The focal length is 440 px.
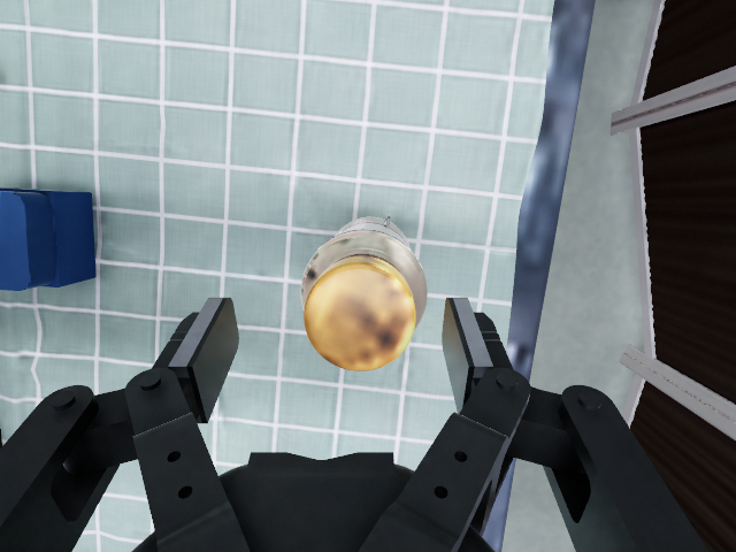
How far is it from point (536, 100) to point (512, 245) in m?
0.10

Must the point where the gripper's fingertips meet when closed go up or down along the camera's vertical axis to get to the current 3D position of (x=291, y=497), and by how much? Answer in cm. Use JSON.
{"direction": "down", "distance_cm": 2.9}

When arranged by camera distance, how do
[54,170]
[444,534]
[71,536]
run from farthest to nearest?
[54,170] → [71,536] → [444,534]

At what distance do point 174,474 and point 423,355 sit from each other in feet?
0.85

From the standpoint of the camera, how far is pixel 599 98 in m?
0.98

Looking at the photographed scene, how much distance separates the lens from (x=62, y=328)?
33.5 centimetres

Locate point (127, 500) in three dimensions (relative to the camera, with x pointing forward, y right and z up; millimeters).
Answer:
(358, -198, -185)

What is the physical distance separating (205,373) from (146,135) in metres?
0.25

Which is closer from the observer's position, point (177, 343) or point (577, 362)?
point (177, 343)

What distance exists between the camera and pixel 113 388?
1.124ft

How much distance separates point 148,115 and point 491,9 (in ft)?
0.80

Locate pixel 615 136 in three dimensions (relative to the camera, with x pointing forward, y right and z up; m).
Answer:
(0.993, 0.563, 0.318)

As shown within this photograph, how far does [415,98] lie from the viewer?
300mm

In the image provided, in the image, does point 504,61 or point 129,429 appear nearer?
point 129,429

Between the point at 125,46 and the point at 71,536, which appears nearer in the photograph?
the point at 71,536

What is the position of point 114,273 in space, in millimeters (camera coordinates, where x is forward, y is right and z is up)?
(327, -190, 2)

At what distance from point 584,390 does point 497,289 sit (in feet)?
0.71

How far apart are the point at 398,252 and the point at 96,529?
37.5cm

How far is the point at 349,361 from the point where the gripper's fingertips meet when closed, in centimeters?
1.6

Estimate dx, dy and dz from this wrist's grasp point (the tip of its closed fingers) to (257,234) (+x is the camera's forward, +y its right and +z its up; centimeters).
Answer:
(16.2, -7.1, 4.5)

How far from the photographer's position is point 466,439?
89 mm

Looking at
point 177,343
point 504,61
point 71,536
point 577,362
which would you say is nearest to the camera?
point 71,536

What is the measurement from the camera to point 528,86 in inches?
11.68

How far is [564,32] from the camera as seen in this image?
0.29 m

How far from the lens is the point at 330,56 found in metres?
0.30

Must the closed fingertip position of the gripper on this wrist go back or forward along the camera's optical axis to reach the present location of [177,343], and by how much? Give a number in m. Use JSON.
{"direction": "back", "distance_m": 0.024}

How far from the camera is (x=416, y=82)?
298 mm
